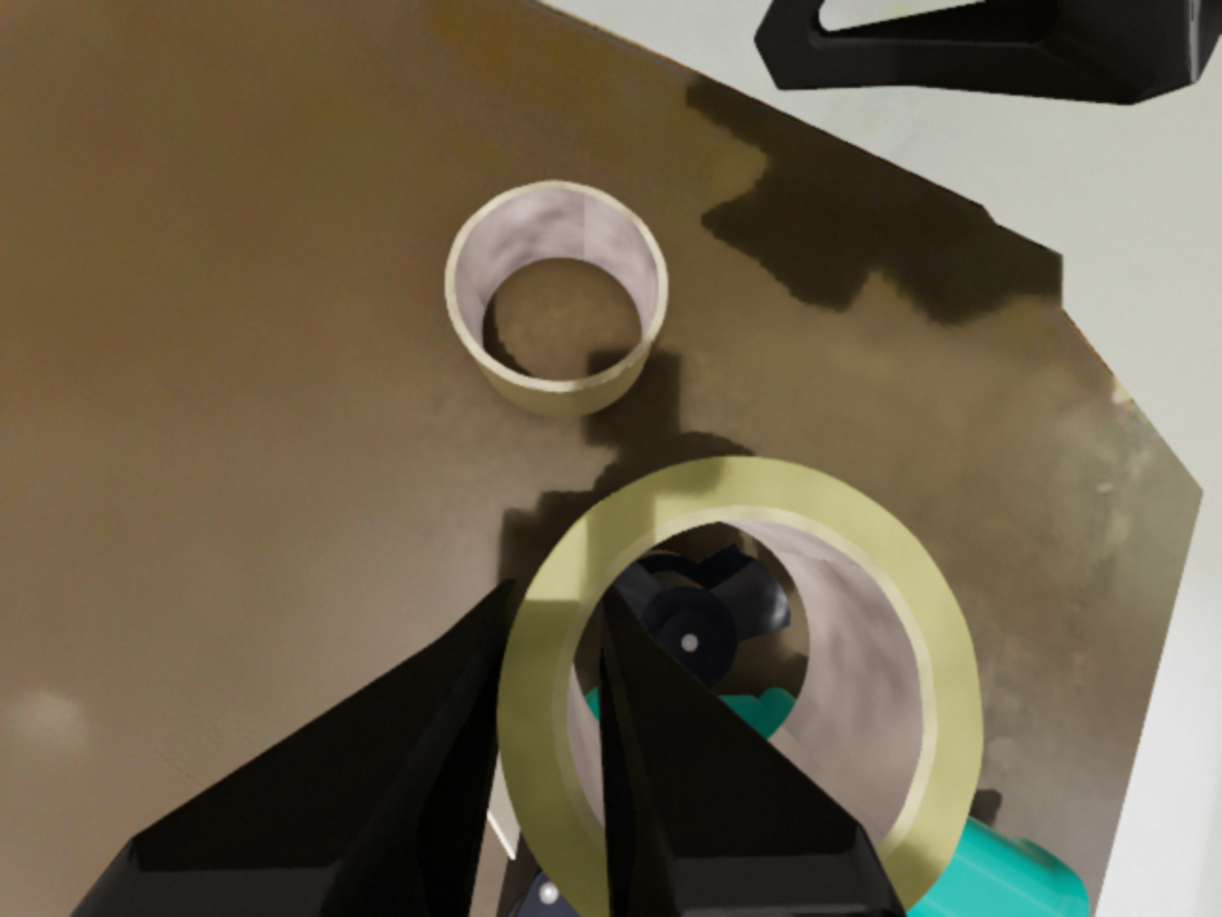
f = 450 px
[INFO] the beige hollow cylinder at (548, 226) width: 8.3 cm
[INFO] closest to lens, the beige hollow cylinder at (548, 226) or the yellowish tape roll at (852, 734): the yellowish tape roll
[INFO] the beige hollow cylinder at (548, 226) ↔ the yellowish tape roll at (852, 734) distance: 20.9 cm
